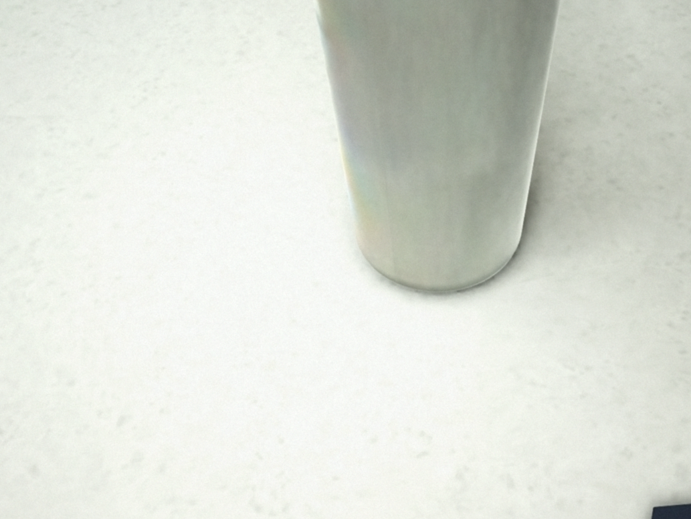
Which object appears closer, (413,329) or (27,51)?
(413,329)

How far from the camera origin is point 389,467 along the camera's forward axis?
362mm

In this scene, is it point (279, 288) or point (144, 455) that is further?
point (279, 288)

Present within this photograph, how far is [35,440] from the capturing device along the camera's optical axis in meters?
0.380

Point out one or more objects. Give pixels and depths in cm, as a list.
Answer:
- grey shaker bottle [455, 43]: 29.9 cm

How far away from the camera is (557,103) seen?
470mm

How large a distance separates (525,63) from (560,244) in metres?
0.119

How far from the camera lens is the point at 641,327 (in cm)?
39.0

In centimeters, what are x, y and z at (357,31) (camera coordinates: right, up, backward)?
(0.4, 6.9, -30.6)

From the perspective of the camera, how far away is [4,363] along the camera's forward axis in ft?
1.322

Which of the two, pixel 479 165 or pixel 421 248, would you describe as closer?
pixel 479 165

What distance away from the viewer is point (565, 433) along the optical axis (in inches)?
14.36

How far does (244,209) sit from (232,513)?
0.143 meters

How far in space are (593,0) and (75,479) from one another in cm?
34.2

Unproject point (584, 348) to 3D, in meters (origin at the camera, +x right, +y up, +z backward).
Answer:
(0.091, -0.034, -0.386)

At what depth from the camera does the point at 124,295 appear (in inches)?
16.52

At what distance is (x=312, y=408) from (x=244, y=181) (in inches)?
4.85

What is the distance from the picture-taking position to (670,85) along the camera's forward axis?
1.548ft
